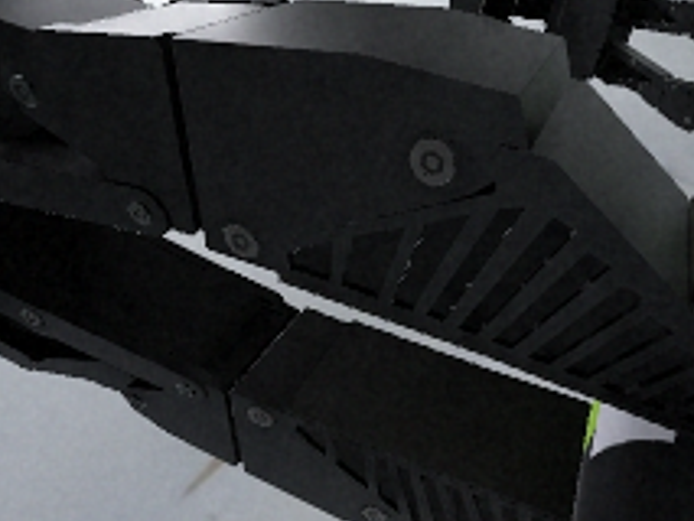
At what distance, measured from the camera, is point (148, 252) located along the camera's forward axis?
0.114 meters

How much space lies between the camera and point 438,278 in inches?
2.34

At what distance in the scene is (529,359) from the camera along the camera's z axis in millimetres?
58

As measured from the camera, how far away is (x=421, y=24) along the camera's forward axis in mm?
62

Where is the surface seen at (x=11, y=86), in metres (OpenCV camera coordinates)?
(-0.033, -0.017, 0.074)

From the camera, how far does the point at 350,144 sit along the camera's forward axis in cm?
5.7

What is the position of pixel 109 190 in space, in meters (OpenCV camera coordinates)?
(-0.026, -0.007, 0.076)

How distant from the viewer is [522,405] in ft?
0.289

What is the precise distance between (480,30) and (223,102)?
0.028 m

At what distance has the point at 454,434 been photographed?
3.27 inches

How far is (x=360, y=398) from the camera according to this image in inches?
3.50

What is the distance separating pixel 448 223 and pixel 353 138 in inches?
0.48

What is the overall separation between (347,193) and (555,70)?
2.6 cm

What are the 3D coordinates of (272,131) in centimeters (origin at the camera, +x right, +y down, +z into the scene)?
(-0.6, -1.2, 6.1)

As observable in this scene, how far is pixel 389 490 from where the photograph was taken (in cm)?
8.9
